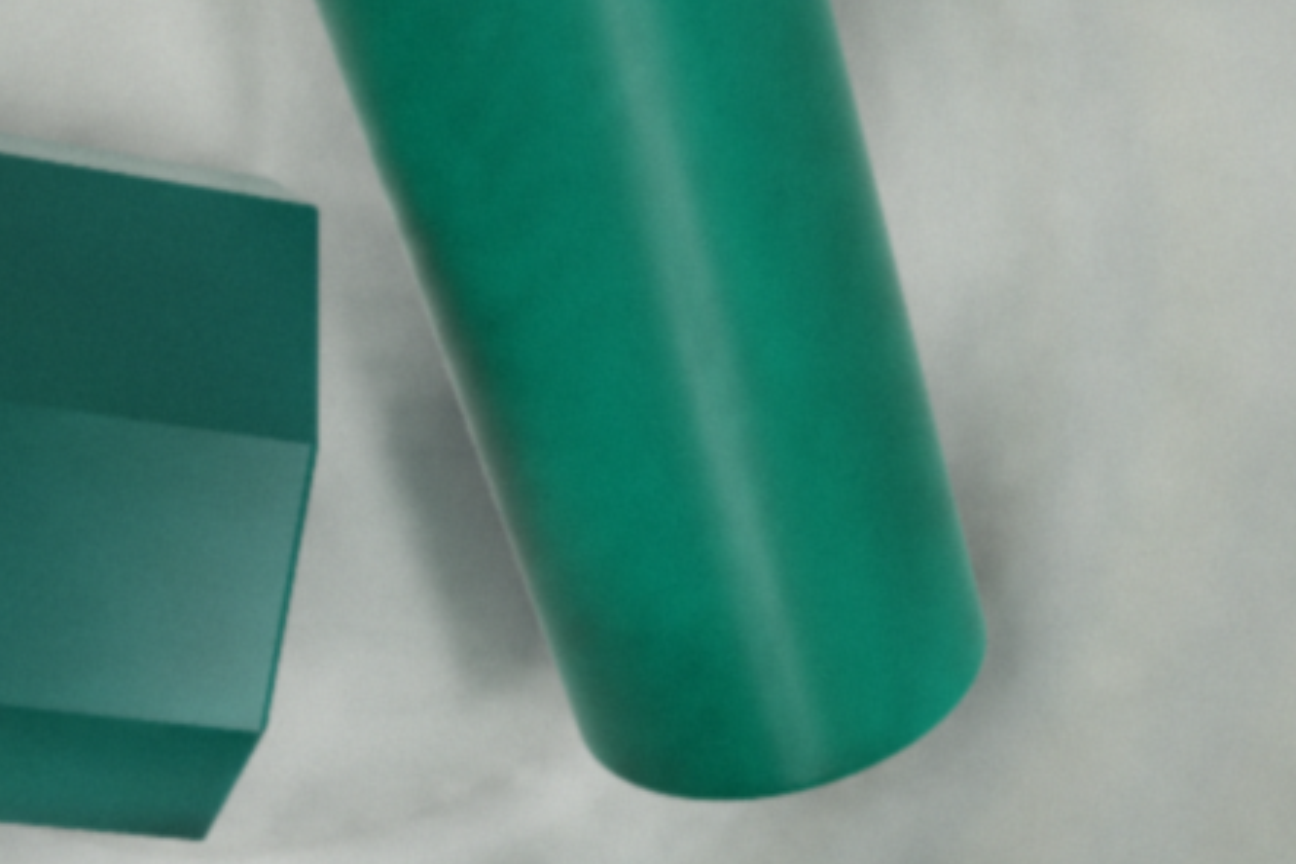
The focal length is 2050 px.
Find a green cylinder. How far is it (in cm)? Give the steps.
Position in the image: (605, 150)
Endpoints: (444, 356), (893, 244)
Apparent size = sqrt((893 - 444)^2 + (356 - 244)^2) = 463 px
True size ≈ 2.8 cm
Depth = focal length * true size / apparent size = 2050 * 2.8 / 463 = 12.4 cm
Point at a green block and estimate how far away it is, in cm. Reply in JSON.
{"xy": [77, 561], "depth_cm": 10.8}
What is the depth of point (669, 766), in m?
0.135
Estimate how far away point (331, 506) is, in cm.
14.9
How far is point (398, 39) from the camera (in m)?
0.114
